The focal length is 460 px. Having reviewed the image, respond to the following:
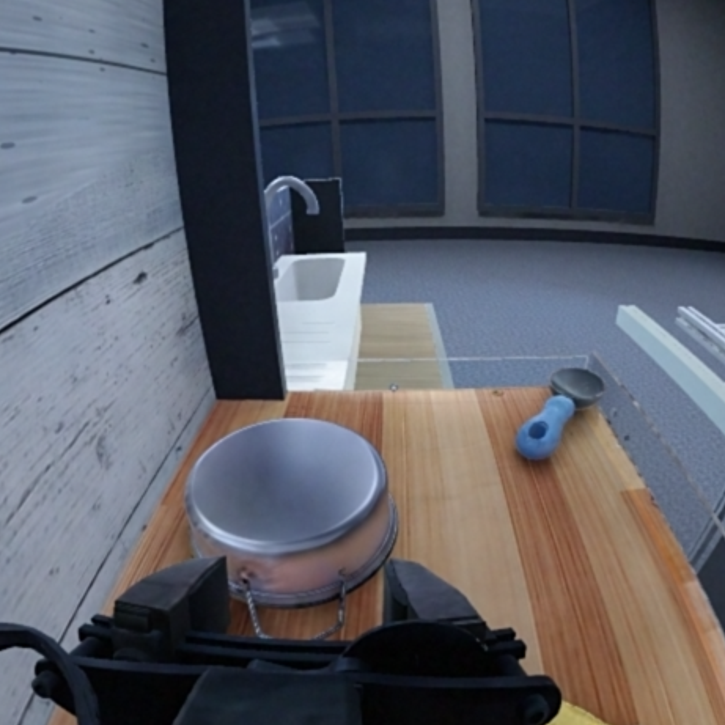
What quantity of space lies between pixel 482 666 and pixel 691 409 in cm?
156.7

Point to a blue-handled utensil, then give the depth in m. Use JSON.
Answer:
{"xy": [576, 392], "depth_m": 0.276}

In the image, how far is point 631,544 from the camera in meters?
0.17

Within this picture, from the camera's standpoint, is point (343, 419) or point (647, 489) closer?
point (647, 489)

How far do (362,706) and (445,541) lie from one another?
0.424 ft

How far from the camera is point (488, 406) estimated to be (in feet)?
0.91

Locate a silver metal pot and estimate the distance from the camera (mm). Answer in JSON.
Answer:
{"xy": [279, 488], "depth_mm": 175}

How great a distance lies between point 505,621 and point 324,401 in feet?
0.58

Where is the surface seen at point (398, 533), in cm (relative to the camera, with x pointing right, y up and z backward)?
(1.6, -7.6, -19.1)

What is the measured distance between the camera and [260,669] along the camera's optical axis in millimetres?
67

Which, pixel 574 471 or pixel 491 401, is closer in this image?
pixel 574 471

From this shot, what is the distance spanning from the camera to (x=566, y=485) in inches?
8.23

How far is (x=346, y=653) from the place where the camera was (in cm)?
7.2

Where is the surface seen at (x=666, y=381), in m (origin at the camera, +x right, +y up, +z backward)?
(1.092, -0.077, -1.387)

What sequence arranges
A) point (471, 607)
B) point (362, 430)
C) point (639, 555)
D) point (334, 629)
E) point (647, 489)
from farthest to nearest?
point (362, 430) → point (647, 489) → point (639, 555) → point (334, 629) → point (471, 607)

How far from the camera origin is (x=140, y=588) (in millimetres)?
87

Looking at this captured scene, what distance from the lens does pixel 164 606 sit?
0.08m

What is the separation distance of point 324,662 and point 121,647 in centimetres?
4.3

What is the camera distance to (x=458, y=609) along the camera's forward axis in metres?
0.09
